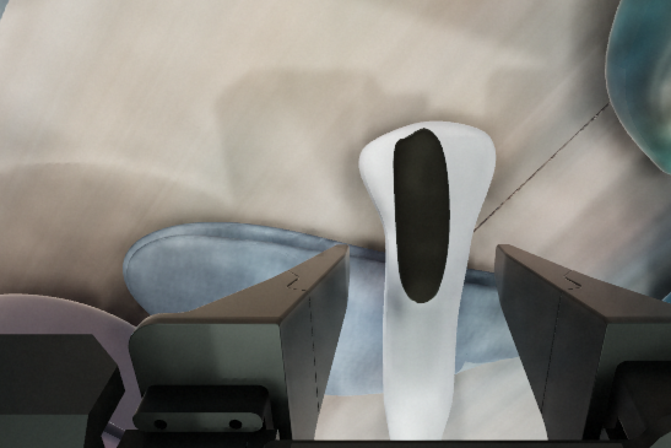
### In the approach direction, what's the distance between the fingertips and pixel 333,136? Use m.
0.012 m.

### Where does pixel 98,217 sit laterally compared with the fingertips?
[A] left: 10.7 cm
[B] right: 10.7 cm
A

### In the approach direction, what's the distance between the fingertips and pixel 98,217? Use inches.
0.6 in.

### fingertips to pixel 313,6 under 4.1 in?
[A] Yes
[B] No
A

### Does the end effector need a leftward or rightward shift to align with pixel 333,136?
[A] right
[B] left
B

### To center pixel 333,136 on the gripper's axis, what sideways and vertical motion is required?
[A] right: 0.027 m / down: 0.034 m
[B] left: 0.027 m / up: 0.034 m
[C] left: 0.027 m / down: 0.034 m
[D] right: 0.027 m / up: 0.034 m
B

